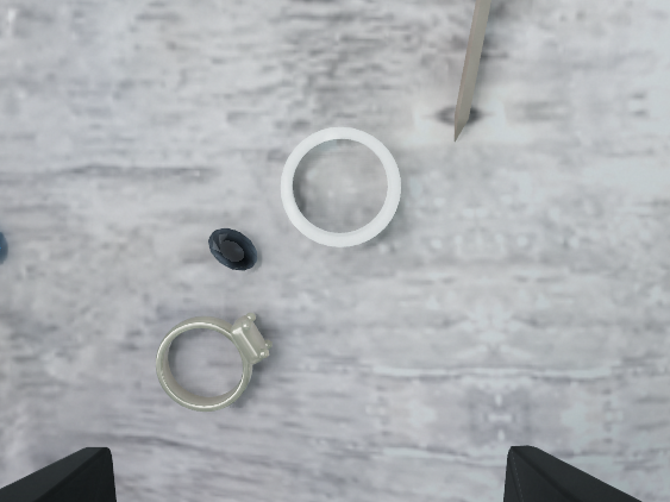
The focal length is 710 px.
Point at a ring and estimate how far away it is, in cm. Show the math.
Location: (240, 338)
Edges: (156, 367), (261, 360)
Size in pixels = sqrt((261 - 156)^2 + (367 - 360)^2) = 105 px
Physical size: about 2.0 cm
Distance = focal length * physical size / size in pixels = 710 * 2.0 / 105 = 13.5 cm
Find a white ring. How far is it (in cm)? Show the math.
Location: (364, 234)
Edges: (280, 187), (401, 187)
Size in pixels = 401 - 280 = 121 px
Physical size: about 2.1 cm
Distance = focal length * physical size / size in pixels = 710 * 2.1 / 121 = 12.3 cm
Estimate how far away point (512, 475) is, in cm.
7.7
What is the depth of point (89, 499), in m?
0.071
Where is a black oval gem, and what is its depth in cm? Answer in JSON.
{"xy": [229, 239], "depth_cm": 12.6}
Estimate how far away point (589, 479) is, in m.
0.064
